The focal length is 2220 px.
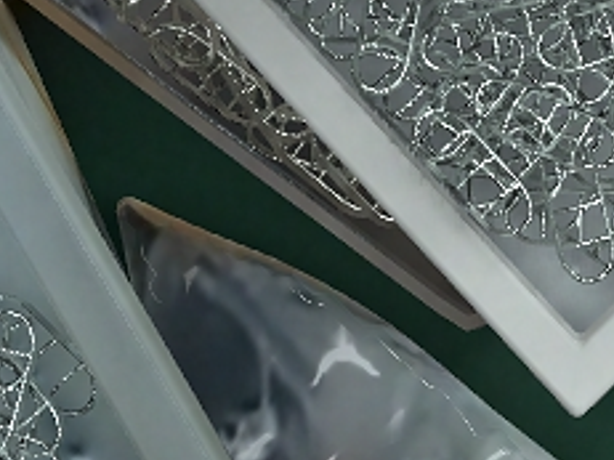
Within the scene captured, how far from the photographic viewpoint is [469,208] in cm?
77.6

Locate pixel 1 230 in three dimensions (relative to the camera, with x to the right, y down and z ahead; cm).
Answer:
(-11.1, 0.0, 81.3)

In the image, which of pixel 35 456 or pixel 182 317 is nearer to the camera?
pixel 35 456

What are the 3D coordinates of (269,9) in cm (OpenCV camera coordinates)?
(-1.3, -7.9, 80.3)

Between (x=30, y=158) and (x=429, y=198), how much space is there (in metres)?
0.141

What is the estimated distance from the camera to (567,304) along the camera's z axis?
0.799 meters

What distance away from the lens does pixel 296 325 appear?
82.4 cm

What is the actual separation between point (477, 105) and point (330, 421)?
134mm

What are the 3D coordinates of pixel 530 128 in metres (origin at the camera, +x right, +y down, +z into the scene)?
(0.081, -0.037, 0.806)

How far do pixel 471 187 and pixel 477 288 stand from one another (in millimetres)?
37

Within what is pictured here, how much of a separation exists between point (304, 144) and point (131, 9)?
8.3 cm

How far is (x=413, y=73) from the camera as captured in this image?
0.813 meters

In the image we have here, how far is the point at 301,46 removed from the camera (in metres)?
0.800

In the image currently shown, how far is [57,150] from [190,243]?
0.203 feet

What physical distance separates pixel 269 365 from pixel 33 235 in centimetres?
10.7

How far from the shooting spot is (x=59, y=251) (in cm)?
77.4

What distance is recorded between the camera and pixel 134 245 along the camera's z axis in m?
0.862

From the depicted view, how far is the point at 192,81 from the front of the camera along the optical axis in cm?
87.8

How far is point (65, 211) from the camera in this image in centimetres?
77.8
